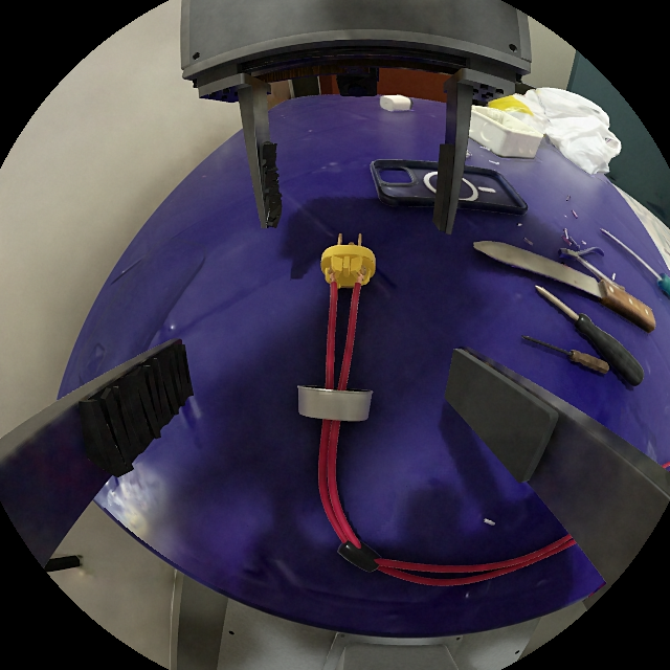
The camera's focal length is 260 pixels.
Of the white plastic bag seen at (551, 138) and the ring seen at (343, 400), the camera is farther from the white plastic bag.
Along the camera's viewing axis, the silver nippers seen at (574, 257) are 15.6 centimeters out.
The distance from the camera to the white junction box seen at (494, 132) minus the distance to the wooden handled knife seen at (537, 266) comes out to 7.3 centimeters.
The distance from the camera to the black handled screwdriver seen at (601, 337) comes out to 11.5 centimeters.
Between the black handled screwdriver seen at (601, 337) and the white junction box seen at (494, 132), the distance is 29.8 centimeters.
